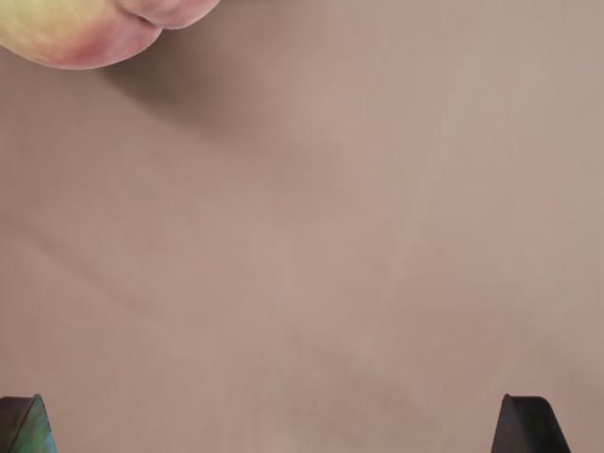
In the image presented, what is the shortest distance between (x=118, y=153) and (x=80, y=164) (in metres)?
0.016

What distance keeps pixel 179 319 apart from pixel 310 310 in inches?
2.34

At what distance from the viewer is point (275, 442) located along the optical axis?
32.6 centimetres

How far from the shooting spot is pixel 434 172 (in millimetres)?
245

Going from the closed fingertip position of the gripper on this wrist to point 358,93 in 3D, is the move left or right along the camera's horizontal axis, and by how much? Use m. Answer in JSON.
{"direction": "right", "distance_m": 0.024}

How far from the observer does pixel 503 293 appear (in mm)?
274

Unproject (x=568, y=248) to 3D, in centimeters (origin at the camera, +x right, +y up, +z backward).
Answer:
(11.1, -0.9, -26.1)

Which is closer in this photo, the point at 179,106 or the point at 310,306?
the point at 179,106

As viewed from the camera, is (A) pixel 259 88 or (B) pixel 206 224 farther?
(B) pixel 206 224

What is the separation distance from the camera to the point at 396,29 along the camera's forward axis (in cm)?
21.7

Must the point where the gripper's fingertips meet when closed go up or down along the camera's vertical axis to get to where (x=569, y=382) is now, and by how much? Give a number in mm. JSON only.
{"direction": "down", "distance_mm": 41}

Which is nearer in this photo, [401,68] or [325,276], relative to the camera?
[401,68]

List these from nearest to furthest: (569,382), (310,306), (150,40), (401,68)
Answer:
(150,40)
(401,68)
(310,306)
(569,382)

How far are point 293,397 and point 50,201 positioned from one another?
0.147 m

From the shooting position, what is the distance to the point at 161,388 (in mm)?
308

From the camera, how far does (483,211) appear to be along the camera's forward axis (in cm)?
25.3

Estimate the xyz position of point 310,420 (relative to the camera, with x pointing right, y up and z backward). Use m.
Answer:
(0.005, -0.098, -0.317)

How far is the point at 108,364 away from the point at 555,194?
0.706 ft

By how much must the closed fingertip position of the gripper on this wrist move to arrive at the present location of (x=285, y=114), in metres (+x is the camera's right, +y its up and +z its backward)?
(-0.002, 0.075, -0.103)

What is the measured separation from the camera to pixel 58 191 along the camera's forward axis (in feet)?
0.829

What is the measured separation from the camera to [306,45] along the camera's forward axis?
22.1cm

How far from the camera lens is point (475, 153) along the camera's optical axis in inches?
9.46

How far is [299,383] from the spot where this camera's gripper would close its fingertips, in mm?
178

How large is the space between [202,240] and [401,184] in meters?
0.086

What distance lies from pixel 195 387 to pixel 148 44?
17.8cm

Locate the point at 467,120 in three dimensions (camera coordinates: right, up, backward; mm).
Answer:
(62, 40, -233)

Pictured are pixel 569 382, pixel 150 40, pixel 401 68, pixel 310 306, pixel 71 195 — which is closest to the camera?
pixel 150 40
